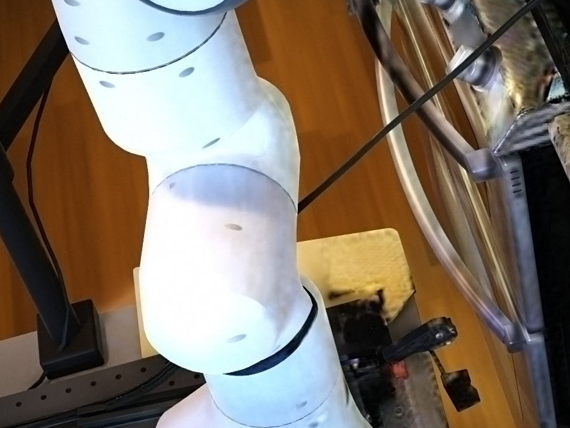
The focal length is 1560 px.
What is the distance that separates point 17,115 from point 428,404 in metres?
0.461

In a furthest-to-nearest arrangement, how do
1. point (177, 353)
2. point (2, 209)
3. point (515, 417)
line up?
1. point (515, 417)
2. point (2, 209)
3. point (177, 353)

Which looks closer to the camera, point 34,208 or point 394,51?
point 34,208

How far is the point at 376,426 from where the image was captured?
1414 mm

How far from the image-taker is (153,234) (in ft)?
3.591

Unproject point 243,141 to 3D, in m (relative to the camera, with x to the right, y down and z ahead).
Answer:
(-0.029, -0.052, 1.108)

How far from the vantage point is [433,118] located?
171.6 cm

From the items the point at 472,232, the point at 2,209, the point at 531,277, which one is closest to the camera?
the point at 2,209

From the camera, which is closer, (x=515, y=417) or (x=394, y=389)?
(x=394, y=389)

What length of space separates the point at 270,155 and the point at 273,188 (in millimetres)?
25

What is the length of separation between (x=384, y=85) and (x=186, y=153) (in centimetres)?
120.7

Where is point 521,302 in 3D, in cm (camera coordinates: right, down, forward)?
(27.3, 10.2, 180.1)

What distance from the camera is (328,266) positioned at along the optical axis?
5.188 feet

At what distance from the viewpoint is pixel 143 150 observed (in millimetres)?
1031

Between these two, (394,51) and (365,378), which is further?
(394,51)

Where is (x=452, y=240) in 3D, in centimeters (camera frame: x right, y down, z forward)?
(27.6, 4.4, 256.8)

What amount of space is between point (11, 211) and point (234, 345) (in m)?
0.426

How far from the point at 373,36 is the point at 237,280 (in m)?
0.840

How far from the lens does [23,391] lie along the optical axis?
5.031 ft

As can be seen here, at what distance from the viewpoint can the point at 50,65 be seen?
1.453 m

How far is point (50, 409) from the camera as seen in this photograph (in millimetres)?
1511

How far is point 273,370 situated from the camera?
1192 mm

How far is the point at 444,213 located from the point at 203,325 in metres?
1.567
